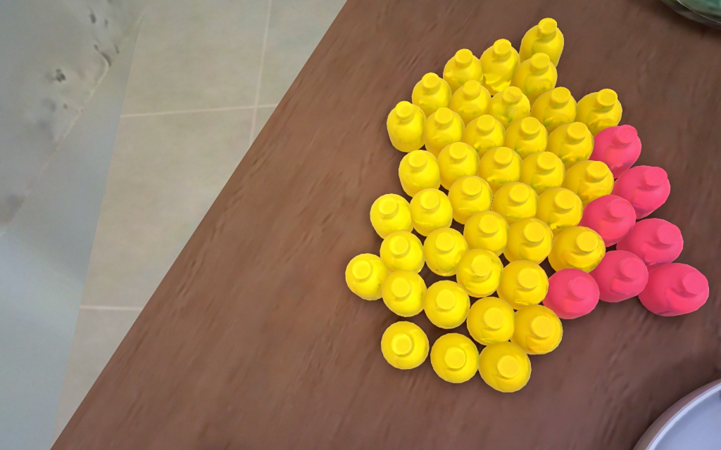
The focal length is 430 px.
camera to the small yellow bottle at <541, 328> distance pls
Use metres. 0.23m
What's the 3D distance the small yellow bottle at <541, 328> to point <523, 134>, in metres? 0.12m
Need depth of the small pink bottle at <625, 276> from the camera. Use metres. 0.23m
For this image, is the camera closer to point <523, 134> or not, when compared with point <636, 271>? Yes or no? no
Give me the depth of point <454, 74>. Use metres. 0.30m
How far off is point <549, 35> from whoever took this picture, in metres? 0.28m
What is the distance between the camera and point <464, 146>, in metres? 0.27m
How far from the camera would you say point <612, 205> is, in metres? 0.24m
